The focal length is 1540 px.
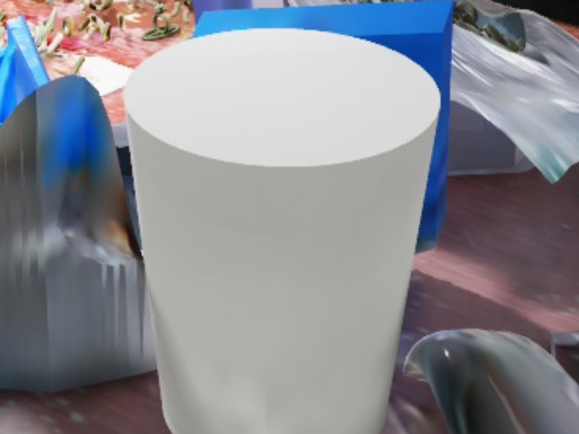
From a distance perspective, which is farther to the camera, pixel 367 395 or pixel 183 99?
pixel 367 395

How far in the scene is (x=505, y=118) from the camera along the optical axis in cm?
72.5

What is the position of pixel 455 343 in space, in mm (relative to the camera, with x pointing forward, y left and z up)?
(609, -65, -50)

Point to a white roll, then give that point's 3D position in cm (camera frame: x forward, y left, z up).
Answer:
(323,224), at (53.5, -1.2, -0.2)

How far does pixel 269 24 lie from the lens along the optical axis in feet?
2.088

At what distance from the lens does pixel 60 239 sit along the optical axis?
2.044ft

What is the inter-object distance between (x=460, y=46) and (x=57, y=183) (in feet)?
0.829

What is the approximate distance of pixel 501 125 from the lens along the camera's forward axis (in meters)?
0.720

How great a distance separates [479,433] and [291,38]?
0.558ft

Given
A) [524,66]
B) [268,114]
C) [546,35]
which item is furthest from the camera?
[546,35]

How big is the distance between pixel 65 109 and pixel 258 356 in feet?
0.417

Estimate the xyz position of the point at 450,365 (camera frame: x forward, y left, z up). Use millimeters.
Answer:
(600, -62, -58)

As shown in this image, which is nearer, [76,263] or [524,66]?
[76,263]

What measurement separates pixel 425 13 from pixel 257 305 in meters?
0.141

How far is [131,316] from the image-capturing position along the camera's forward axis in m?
0.636

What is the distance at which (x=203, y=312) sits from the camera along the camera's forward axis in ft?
1.852

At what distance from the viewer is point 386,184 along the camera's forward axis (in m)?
0.539

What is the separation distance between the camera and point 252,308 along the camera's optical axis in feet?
1.821
